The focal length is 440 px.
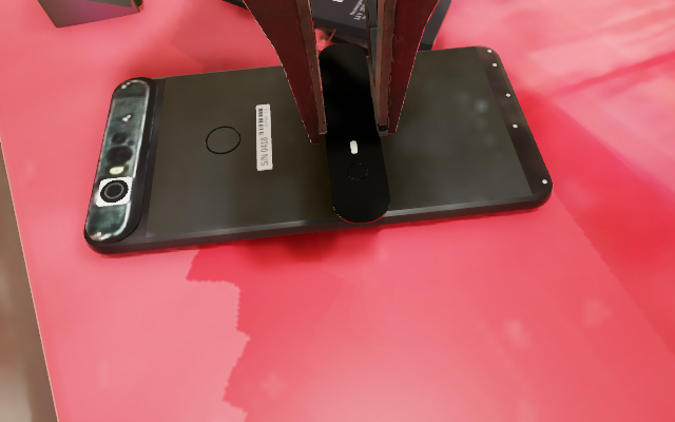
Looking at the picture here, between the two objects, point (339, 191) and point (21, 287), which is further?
point (21, 287)

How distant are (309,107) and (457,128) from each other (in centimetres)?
6.0

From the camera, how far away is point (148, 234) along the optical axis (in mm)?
141

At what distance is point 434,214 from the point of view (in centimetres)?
14.4

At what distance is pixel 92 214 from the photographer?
145 mm

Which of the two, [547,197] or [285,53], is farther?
[547,197]

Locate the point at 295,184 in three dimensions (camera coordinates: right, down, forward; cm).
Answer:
(-1.4, -0.9, 14.9)

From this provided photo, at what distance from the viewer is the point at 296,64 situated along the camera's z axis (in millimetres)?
113

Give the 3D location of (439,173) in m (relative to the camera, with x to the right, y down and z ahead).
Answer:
(0.034, -0.013, 0.149)

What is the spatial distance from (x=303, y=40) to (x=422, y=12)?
0.096 ft

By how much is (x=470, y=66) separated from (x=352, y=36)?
5.4 centimetres

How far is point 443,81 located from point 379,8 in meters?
0.067

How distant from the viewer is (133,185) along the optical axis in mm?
150

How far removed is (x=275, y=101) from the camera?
0.167 m

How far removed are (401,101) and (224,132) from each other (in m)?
0.068

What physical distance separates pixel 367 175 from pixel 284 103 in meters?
0.052

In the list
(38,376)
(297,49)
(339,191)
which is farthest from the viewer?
(38,376)

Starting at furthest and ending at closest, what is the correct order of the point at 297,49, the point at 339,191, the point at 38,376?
the point at 38,376
the point at 339,191
the point at 297,49

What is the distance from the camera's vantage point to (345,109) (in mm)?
148

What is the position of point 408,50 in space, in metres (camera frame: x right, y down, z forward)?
(0.018, -0.041, 0.114)

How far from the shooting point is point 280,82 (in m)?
0.173

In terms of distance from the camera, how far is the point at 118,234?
141 millimetres

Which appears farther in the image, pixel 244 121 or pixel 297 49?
pixel 244 121
